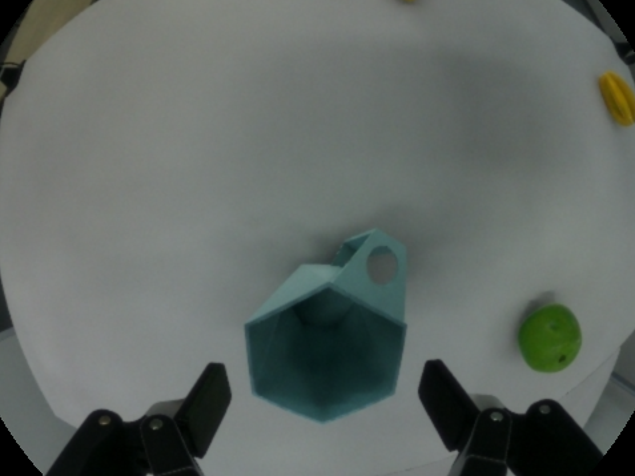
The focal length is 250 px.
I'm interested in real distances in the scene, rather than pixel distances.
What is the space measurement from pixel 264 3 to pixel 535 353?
47.1cm

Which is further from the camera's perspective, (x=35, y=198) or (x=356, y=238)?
(x=35, y=198)

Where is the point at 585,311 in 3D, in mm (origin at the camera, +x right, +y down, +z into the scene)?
(427, 122, 226)

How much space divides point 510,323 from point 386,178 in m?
0.225

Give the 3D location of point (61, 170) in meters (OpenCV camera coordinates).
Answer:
(-0.328, -0.083, 0.195)

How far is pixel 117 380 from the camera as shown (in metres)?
0.226

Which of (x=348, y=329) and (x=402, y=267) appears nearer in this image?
(x=402, y=267)

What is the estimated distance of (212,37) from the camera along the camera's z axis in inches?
7.27

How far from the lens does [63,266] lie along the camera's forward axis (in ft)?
0.684

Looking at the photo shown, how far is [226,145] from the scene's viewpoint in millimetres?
199

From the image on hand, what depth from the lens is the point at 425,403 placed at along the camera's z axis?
3.41 inches

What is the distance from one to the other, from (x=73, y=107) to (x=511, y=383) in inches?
27.41

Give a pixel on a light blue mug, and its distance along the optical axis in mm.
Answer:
[296, 359], 159 mm

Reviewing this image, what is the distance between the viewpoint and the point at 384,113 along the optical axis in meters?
0.197

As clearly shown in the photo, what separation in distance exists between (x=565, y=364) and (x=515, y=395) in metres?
0.127

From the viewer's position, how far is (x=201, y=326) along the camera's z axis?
0.216 meters

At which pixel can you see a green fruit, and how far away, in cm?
(546, 331), 17.2 cm

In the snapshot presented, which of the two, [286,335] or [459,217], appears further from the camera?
[459,217]

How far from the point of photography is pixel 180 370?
0.222m
